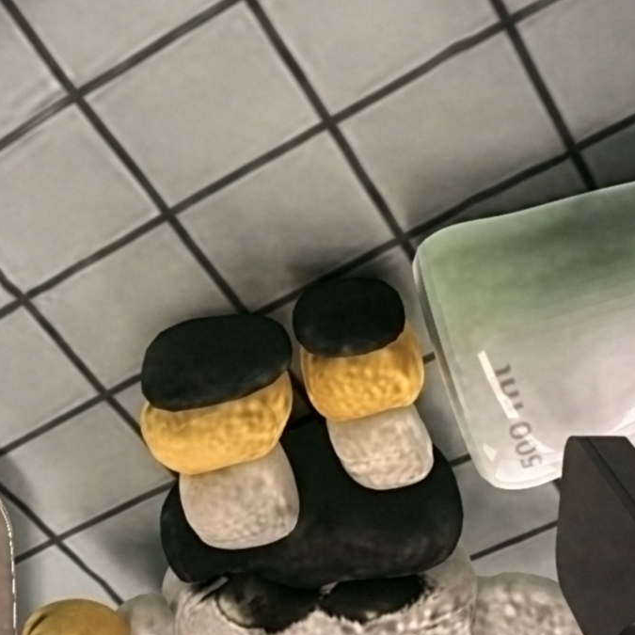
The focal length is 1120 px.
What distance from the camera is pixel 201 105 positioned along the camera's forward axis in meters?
0.26

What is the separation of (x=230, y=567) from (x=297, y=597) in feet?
0.06

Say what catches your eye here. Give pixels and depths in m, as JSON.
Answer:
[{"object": "plush toy", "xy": [333, 539], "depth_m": 0.271}]

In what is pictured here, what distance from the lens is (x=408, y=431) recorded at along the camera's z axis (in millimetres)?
270

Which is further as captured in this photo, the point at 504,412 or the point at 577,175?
the point at 577,175

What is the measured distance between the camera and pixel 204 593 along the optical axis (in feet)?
0.93

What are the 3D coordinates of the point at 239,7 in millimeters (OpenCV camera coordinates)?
(-17, -68, 246)

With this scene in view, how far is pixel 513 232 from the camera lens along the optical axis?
0.813 ft

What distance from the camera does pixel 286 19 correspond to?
0.812 feet

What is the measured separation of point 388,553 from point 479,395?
58 millimetres

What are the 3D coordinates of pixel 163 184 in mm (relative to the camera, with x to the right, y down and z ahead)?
(-37, -32, 270)

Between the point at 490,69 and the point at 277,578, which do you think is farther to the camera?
the point at 277,578

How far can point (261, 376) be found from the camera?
0.26m

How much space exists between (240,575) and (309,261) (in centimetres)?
8.0

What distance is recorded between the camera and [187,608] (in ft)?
0.93

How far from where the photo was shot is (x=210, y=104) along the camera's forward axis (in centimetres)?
25.8

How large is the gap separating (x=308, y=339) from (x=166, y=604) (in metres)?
0.09

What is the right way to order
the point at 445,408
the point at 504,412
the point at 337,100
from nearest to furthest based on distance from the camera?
1. the point at 504,412
2. the point at 337,100
3. the point at 445,408
